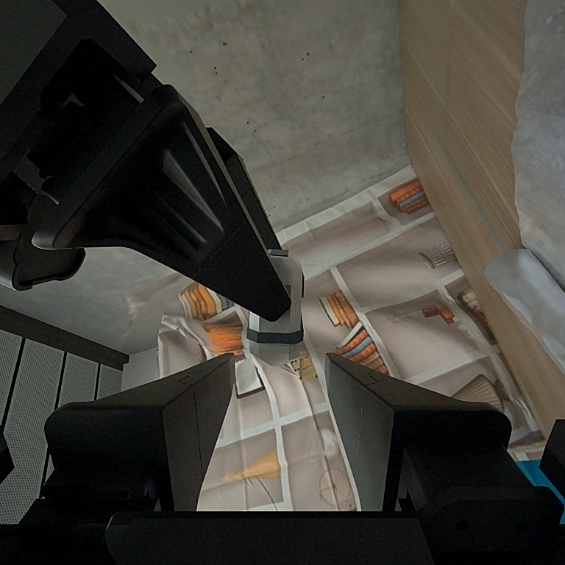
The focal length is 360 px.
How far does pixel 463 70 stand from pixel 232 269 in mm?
564

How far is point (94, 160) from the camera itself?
0.094m

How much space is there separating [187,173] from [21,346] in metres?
1.711

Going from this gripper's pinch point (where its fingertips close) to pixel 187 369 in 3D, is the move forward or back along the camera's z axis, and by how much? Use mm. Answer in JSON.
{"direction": "back", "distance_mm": 35}

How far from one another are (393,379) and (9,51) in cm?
11.8

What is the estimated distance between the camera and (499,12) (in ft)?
1.266

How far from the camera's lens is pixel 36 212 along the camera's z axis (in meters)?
0.144

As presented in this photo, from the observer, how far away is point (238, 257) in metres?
0.122

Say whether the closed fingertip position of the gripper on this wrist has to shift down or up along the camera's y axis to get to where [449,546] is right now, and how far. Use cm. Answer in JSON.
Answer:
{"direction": "down", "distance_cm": 1.9}

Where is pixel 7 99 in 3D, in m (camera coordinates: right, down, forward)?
(-0.050, -0.033, 0.065)

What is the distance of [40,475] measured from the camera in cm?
136.6

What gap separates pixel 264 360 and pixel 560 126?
1.099 ft

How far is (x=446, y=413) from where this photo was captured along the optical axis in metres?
0.085

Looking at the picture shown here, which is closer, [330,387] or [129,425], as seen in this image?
[129,425]

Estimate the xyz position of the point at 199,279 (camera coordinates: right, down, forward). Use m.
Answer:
(-0.028, -0.001, 0.123)

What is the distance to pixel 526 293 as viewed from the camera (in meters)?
0.442

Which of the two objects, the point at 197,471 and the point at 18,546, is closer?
the point at 18,546

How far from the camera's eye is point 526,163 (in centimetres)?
36.3

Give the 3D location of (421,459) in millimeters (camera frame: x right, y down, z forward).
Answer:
(32, 40, 82)

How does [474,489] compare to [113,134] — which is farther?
[113,134]

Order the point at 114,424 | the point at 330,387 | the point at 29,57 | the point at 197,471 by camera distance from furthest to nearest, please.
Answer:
the point at 330,387
the point at 197,471
the point at 114,424
the point at 29,57

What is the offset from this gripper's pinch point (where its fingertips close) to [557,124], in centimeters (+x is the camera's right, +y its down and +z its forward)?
(23.7, -17.0, 14.9)

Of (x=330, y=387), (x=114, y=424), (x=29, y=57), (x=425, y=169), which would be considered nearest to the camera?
(x=29, y=57)

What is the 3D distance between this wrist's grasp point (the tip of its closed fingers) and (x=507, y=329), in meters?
0.663

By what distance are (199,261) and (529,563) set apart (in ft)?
0.370

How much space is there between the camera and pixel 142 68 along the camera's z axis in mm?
88
